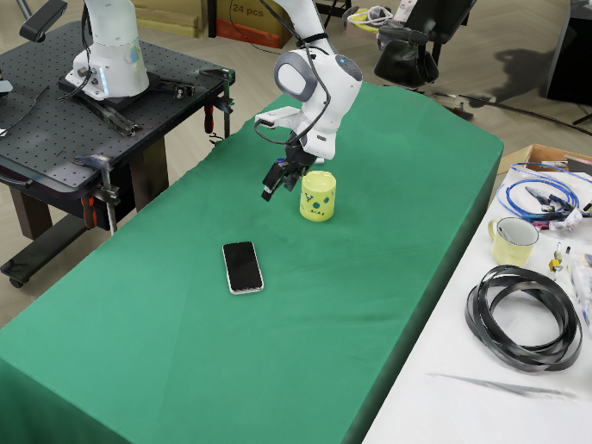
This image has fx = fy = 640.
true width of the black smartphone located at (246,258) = 7 centimeters.
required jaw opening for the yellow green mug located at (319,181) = 8 centimeters.
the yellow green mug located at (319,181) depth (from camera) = 157 centimeters.
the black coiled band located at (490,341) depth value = 131 centimeters.
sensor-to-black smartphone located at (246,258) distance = 147 centimeters.
